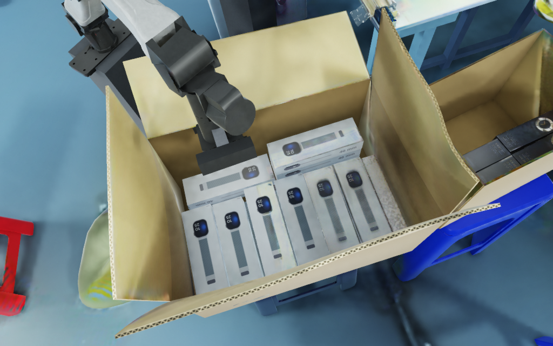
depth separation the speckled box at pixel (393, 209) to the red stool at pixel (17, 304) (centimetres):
44.8
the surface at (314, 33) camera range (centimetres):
82.0
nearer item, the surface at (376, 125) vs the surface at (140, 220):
surface at (140, 220)
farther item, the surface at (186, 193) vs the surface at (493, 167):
surface at (186, 193)
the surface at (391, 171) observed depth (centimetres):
84.5
